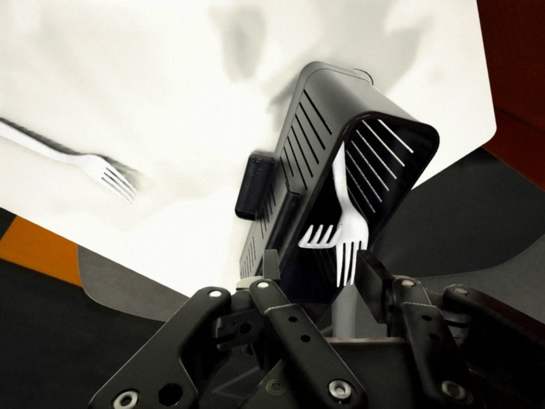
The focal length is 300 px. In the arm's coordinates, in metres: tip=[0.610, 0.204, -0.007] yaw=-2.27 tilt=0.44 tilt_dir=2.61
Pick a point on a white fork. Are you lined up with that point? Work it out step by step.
White fork: at (323, 244)
Going straight down, the gripper lands at: (307, 238)
Gap right in the image ≈ 0.013 m
Gap up in the image ≈ -0.011 m
Image right, in the arm's axes = (cos(yaw), sin(yaw)) = (cos(-2.27), sin(-2.27)) = (-0.644, -0.765)
Image up, in the arm's axes = (-sin(yaw), cos(yaw)) = (0.765, -0.644)
Move = gap right × image right + gap up × image up = 0.013 × (-0.644, -0.765) + (-0.011) × (0.765, -0.644) = (-0.017, -0.003) m
Target = tip + move = (0.610, 0.204) + (-0.017, -0.003) = (0.593, 0.201) m
Distance to move = √((-0.017)² + (-0.003)²) = 0.017 m
Lined up (within 0.02 m)? 0.017 < 0.02, so yes
